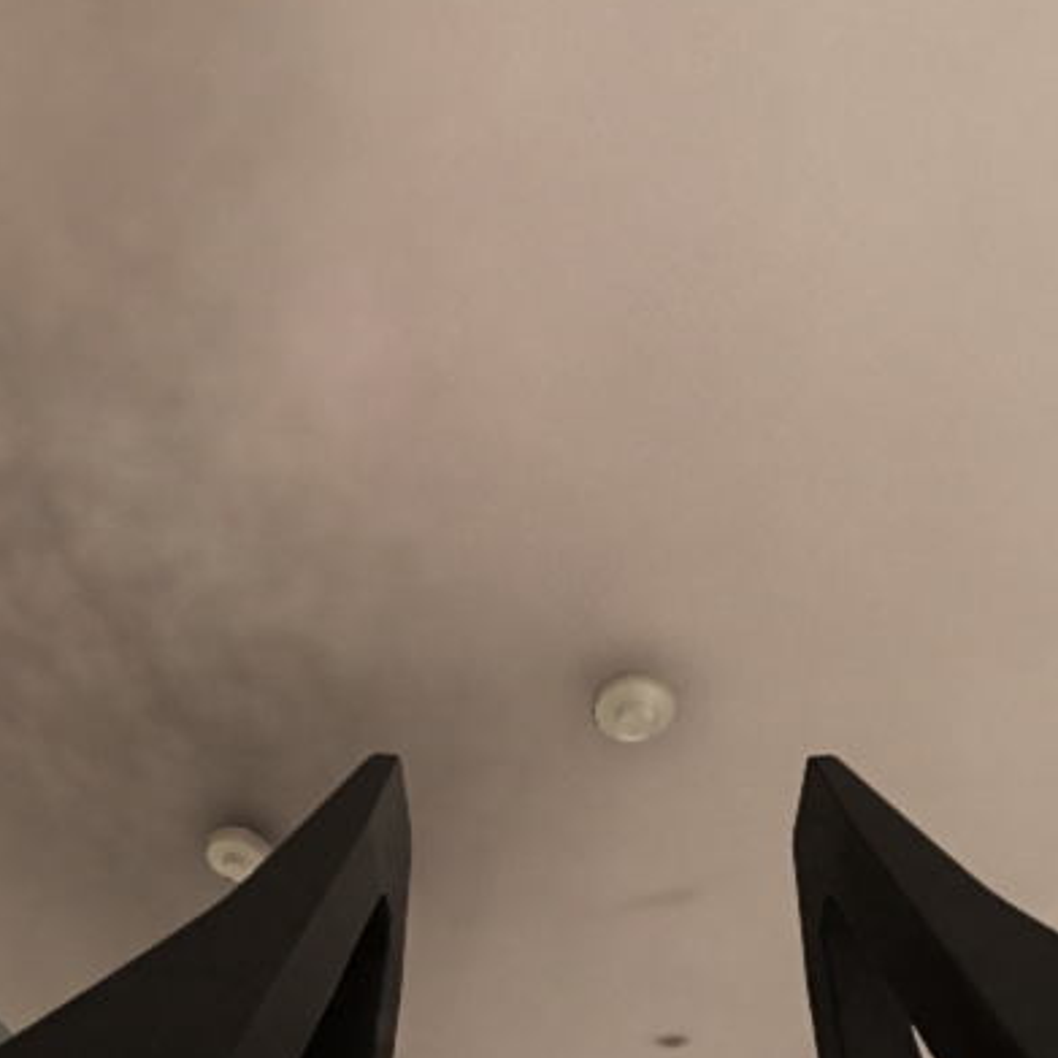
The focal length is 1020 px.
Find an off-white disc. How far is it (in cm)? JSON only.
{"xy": [637, 694], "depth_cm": 15.4}
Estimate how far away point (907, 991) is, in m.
0.07
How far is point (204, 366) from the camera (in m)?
0.14
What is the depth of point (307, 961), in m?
0.06
